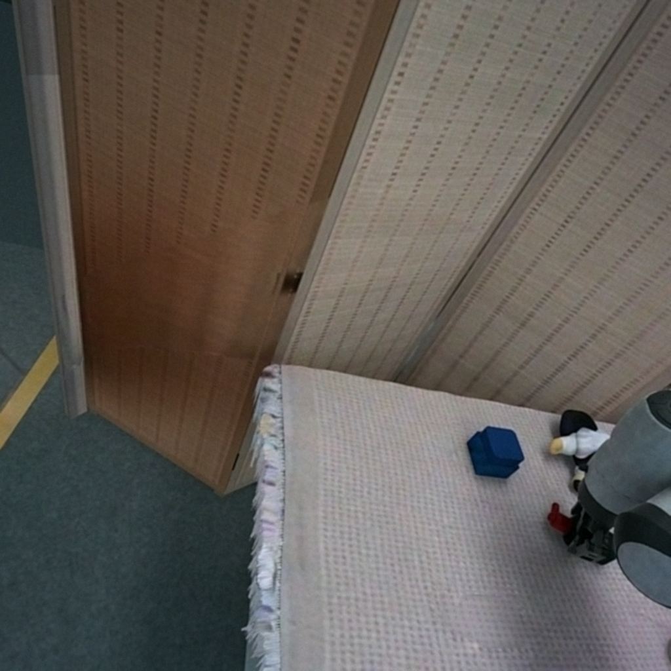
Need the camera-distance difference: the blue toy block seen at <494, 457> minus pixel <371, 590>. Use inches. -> The blue toy block seen at <494, 457> is 5.8 inches farther back.
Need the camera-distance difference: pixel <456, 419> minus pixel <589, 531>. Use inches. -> Pixel <456, 419> is 6.9 inches farther back.
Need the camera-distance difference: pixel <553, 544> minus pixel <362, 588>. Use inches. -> Pixel <553, 544> is 5.4 inches farther back.
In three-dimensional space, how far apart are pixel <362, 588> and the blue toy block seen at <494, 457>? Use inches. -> I get 11.6 inches.
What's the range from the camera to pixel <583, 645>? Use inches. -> Depth: 24.7 inches.
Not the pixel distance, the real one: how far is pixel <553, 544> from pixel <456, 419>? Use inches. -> Estimated: 9.6 inches.
